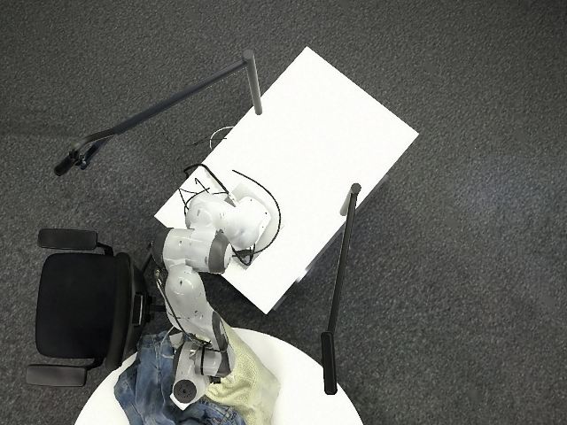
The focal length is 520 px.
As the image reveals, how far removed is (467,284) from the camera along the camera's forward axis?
2.79 m

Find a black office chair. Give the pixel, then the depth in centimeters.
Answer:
(88, 297), 235.2 centimeters

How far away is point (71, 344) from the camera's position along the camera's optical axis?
2314 millimetres

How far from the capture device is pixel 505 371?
270.7 centimetres

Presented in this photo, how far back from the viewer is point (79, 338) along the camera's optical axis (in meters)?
2.32

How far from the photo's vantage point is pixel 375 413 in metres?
2.68

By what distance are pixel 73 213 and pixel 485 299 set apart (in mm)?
2290

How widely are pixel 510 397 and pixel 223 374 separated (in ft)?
5.95

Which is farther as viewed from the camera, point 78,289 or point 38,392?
point 38,392

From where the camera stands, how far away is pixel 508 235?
111.56 inches

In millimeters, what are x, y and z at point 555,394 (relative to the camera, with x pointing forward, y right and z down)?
(2682, 1399, 935)

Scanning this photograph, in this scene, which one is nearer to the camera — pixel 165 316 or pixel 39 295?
pixel 39 295

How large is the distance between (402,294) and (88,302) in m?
1.58

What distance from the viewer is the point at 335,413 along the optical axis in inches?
78.58

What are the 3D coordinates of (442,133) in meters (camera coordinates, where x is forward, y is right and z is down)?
(2.942, 0.896, -0.447)

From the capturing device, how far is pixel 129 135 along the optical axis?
2.98 meters

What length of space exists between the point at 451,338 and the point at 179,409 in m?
1.50

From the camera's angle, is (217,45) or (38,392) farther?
(217,45)
